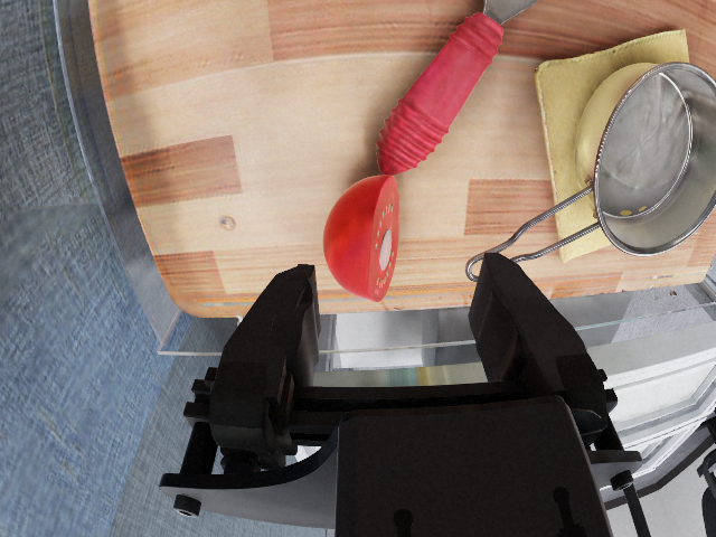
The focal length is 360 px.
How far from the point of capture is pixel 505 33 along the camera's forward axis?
0.403ft

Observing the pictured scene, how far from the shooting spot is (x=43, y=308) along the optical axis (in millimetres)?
155

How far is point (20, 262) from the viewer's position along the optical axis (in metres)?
0.14

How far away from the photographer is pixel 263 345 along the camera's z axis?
0.246 feet

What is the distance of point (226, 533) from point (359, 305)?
37.2cm

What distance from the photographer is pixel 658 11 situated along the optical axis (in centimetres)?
10.2

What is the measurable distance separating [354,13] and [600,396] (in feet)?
0.50

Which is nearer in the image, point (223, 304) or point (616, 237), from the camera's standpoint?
point (616, 237)

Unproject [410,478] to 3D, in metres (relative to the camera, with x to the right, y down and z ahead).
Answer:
(0.005, 0.020, 0.031)

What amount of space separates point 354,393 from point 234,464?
1.17 inches

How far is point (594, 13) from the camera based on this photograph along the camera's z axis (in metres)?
0.11

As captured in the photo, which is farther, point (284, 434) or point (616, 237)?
point (616, 237)

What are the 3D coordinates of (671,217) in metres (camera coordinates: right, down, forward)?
(0.178, -0.029, 0.149)

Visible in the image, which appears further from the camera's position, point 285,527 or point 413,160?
point 285,527

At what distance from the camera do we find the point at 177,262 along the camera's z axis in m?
0.19

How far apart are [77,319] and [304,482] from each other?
226mm

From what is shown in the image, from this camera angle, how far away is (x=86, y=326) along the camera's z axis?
0.637ft

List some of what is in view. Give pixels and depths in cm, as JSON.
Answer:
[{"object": "red tomato", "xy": [373, 233], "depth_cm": 13.2}, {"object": "silver metal pot", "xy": [669, 124], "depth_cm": 13.1}]
